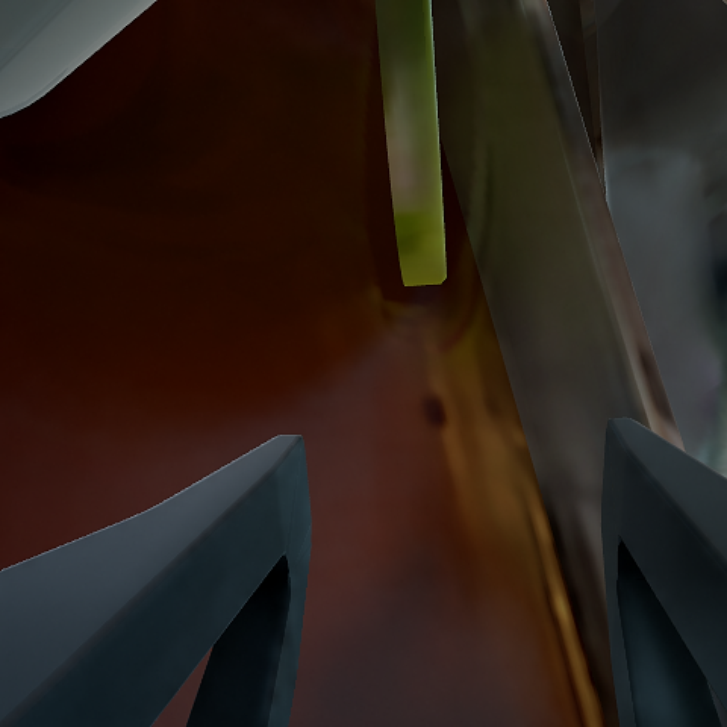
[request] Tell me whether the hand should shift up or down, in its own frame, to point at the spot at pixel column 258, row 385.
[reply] Shift down.
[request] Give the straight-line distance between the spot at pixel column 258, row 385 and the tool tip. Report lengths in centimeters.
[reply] I'd put it at 13.2 centimeters.
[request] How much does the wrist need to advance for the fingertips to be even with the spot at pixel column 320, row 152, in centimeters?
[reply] Around 18.3 centimeters to go.
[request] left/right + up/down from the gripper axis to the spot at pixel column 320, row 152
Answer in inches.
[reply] You'd move 1.6 inches to the left and 0.9 inches down.
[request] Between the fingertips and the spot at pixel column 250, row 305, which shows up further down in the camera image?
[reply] The fingertips are further down in the camera image.
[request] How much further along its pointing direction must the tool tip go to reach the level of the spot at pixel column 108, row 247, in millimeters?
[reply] Estimated 120 millimeters.
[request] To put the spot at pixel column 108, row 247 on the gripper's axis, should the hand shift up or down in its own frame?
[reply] Move the gripper down.
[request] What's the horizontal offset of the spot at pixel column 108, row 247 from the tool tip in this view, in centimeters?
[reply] 7.7 centimeters to the left, more or less.
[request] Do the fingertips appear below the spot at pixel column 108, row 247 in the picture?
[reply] Yes.
